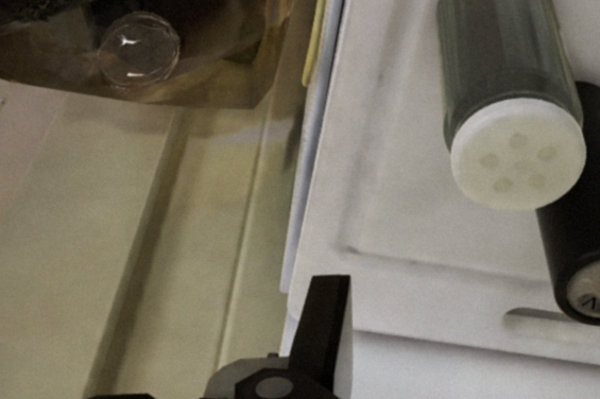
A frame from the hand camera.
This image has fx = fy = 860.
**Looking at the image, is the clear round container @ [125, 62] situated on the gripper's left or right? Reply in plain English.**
From what I can see, left.

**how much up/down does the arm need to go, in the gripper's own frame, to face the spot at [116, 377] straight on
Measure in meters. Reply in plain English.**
Approximately 0.191 m down.

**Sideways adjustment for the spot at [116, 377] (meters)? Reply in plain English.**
For the spot at [116, 377]: 0.201 m left.

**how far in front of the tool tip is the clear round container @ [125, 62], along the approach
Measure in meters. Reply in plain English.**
0.326 m forward.

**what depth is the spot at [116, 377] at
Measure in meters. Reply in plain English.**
I'd estimate 0.509 m.

